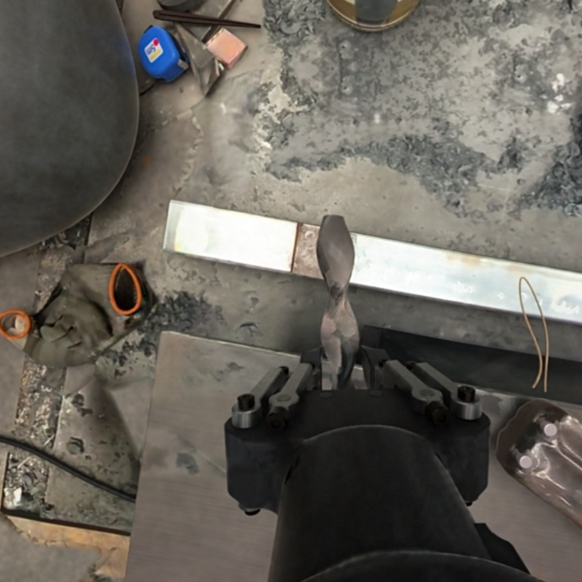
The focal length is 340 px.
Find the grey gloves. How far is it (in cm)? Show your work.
Pixel: (83, 312)
Edge pixels: (23, 352), (138, 273)
Size in the image = √((138 − 23)² + (352 − 273)²) = 140 px
Actual size ≈ 21.9 cm
Depth = focal length × actual size ÷ size in the image = 340 × 21.9 ÷ 140 = 53.2 cm
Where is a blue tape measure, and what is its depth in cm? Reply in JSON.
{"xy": [170, 57], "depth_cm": 48.2}
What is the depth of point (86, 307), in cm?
50.9
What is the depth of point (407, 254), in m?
0.473
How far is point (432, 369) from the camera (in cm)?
14.6
